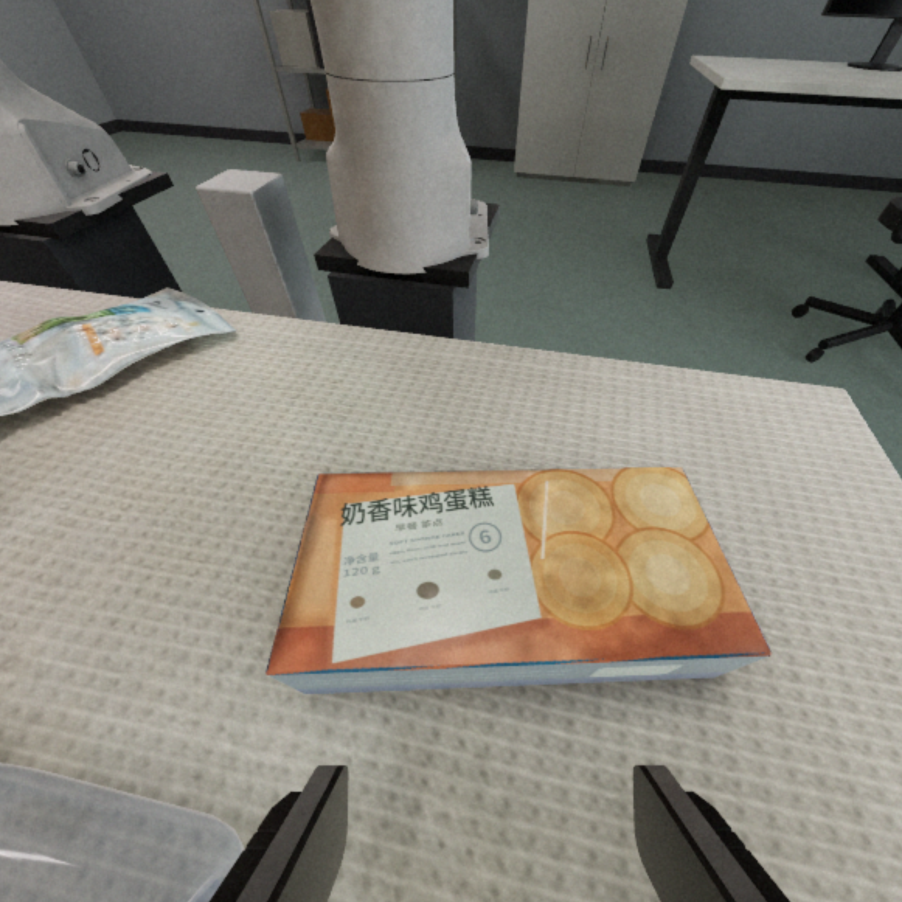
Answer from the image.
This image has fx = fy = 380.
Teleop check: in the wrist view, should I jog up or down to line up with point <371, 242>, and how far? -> 33.7 cm up.
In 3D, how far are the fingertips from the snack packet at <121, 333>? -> 39.8 cm.
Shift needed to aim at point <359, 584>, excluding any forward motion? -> 5.1 cm to the left; 4.1 cm up.
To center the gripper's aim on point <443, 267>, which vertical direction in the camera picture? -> Up.
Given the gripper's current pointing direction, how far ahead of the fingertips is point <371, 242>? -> 26.9 cm.
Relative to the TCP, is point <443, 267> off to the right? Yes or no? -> No.
